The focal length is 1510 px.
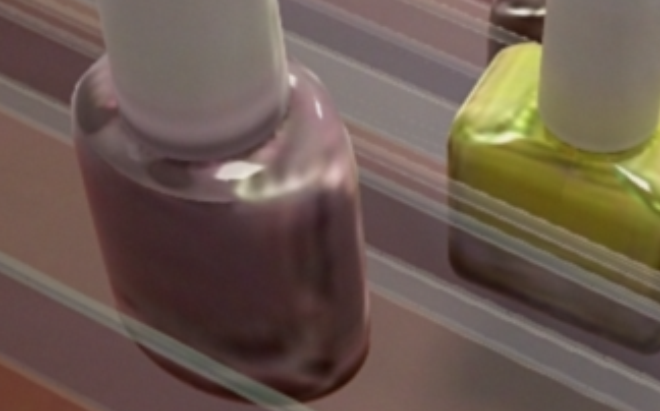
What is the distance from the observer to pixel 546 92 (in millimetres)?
185

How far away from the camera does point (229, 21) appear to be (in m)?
0.138

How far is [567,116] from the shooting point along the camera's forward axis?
183mm

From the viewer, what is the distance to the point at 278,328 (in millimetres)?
169

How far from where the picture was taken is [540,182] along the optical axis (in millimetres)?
191

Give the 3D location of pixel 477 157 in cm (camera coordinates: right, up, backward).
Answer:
(1.9, 0.6, -19.4)

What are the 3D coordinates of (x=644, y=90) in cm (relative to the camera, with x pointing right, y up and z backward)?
(3.8, 1.4, -17.8)

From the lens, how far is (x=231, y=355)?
17.4 cm

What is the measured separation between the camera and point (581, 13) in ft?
0.553

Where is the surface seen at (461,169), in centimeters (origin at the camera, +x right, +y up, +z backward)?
(1.7, 0.5, -19.8)

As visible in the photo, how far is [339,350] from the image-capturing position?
0.578 ft

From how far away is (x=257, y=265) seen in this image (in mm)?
159

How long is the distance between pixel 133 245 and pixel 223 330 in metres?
0.014

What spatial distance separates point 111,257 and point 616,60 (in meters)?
0.062
